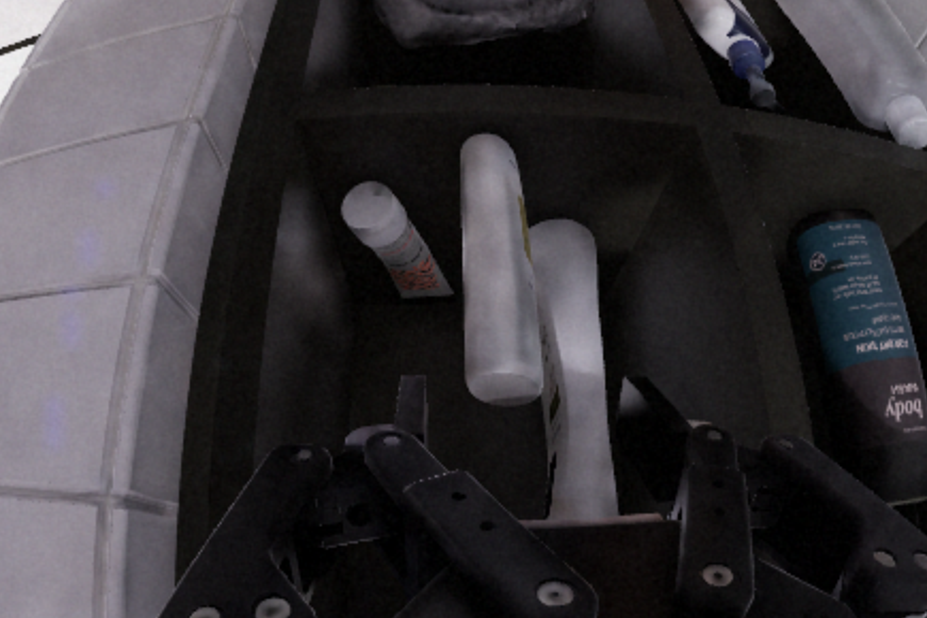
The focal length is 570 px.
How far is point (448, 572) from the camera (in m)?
0.09
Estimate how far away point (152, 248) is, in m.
0.18
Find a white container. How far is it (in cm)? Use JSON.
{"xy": [506, 314], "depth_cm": 21.2}
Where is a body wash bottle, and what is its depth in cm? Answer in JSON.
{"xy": [842, 271], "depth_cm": 26.1}
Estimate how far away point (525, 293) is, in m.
0.22
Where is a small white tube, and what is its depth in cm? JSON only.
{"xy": [416, 275], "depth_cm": 33.5}
